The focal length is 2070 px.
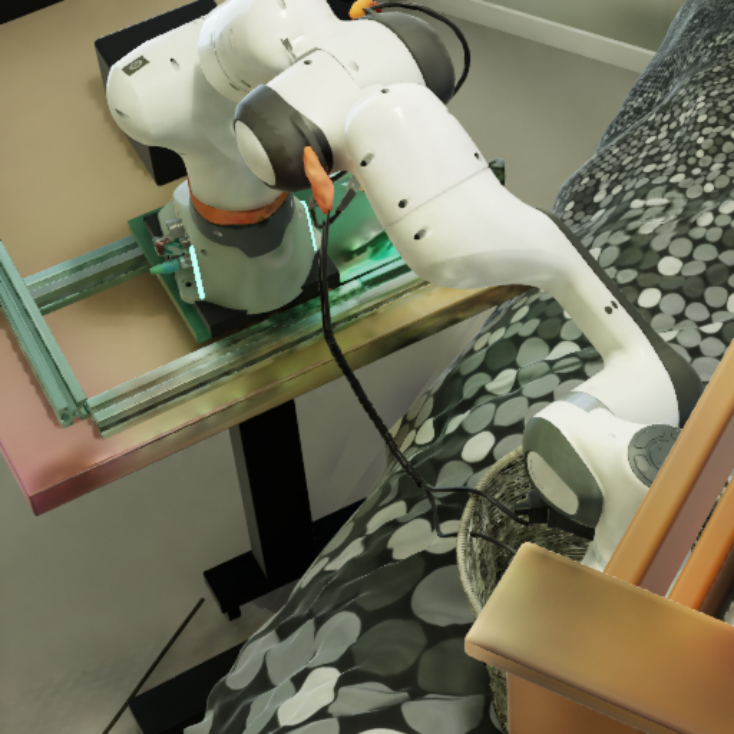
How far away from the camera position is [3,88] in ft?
9.255

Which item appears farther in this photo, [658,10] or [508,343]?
[658,10]

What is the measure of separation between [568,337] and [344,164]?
0.655m

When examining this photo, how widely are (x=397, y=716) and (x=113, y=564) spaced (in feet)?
3.903

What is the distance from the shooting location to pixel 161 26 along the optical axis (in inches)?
105.83

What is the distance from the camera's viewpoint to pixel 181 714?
293.8 cm

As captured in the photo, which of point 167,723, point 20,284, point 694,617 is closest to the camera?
point 694,617

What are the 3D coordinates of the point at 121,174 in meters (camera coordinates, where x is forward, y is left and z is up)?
(2.705, 0.321, 0.252)

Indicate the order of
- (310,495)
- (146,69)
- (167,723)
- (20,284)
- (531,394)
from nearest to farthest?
(146,69) < (531,394) < (20,284) < (167,723) < (310,495)

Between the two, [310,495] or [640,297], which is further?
[310,495]

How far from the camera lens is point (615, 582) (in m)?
0.984

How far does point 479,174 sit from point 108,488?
1619mm

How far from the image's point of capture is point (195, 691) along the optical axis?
9.712 ft

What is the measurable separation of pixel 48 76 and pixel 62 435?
0.616 meters

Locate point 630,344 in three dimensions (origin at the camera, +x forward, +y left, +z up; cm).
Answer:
(188.4, -24.0, 2.0)

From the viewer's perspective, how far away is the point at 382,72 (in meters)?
1.900

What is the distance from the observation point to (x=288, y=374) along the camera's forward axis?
2480mm

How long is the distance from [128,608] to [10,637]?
18.3 centimetres

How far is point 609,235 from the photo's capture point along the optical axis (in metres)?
2.565

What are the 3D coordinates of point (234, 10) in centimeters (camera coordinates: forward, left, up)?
(198.3, 12.7, 34.1)

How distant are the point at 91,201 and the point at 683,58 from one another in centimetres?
84.1

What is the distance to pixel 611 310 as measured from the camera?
1.880 metres

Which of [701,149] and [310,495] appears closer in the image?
[701,149]
